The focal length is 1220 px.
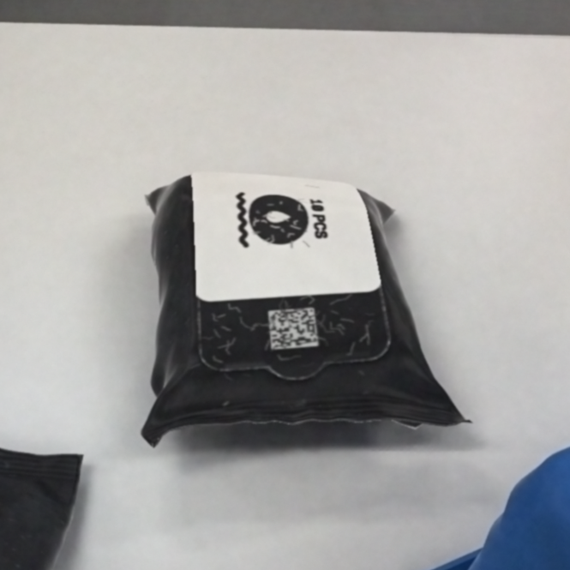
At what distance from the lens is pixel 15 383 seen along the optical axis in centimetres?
36.9

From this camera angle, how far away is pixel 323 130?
1.599 ft

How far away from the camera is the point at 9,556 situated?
0.957 ft

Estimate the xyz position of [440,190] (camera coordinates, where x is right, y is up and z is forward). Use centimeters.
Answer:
(5.8, 3.5, 45.6)

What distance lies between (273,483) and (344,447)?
2.5 cm

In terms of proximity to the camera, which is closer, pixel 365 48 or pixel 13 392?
pixel 13 392

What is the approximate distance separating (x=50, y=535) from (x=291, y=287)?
99 mm

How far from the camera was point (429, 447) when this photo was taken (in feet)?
1.155

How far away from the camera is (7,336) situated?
38.6 cm

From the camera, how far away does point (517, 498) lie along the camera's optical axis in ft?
0.801

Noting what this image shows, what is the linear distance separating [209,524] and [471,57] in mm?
286

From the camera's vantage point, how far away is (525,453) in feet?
1.151

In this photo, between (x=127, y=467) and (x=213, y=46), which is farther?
(x=213, y=46)

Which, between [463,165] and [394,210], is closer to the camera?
[394,210]

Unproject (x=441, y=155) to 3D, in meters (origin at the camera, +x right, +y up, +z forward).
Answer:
(0.061, 0.051, 0.475)

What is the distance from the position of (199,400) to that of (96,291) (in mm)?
86

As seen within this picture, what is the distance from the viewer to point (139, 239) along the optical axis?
0.428m
